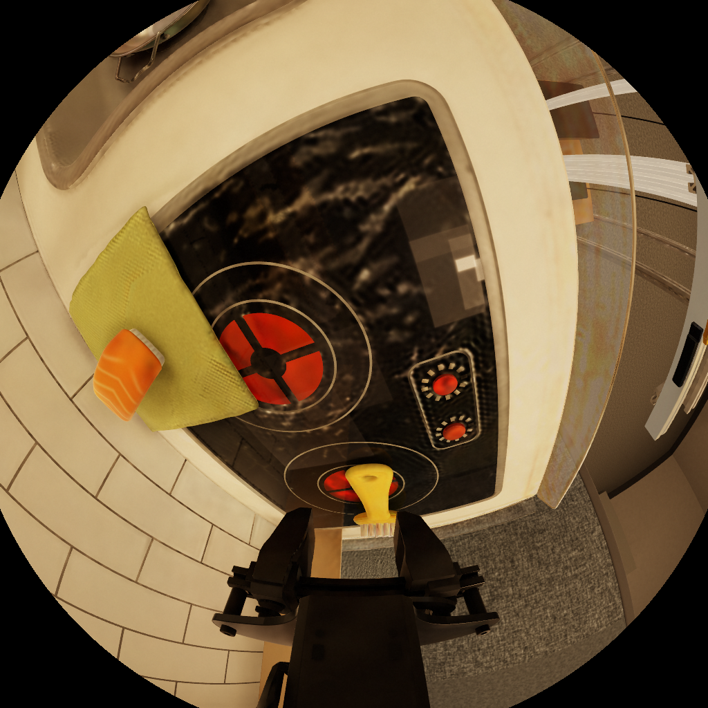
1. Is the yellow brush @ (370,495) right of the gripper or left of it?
right
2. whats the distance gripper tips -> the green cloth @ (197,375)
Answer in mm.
106 mm
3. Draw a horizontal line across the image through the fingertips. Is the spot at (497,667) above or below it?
below
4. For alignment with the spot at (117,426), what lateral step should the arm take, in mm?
161 mm left
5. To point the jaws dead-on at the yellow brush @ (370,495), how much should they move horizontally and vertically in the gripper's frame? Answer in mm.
11 mm right and 19 mm down
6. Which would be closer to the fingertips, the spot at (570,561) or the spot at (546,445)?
the spot at (546,445)
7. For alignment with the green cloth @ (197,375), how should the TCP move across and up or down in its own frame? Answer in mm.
76 mm left and 72 mm up
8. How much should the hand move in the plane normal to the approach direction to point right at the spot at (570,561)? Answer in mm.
305 mm right and 220 mm down
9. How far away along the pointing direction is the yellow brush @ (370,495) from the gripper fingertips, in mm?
43 mm
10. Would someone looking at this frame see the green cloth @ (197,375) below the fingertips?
no
